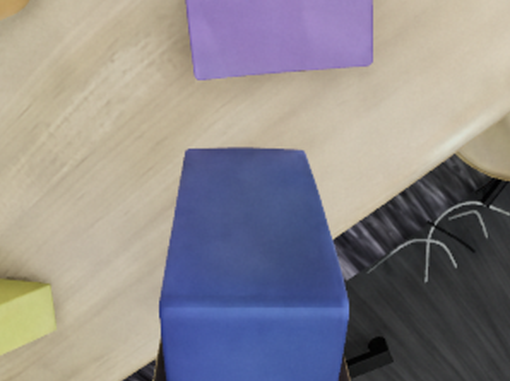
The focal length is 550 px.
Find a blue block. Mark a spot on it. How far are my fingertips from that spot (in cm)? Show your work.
Where the fingertips would meet: pixel (248, 349), depth ≈ 14.5 cm
Blue block: pixel (243, 306), depth ≈ 10.1 cm
Ahead = object depth − fingertip depth = 10.1 − 14.5 = -4.4 cm
Right of the fingertips ≈ -0.2 cm
Down from the fingertips ≈ -1.7 cm
Total distance = √(ahead² + right² + down²) = √((-4.4)² + (-0.2)² + (-1.7)²) = 4.7 cm
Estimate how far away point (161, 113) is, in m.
0.271
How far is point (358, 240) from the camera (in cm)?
148.2
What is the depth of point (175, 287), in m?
0.105
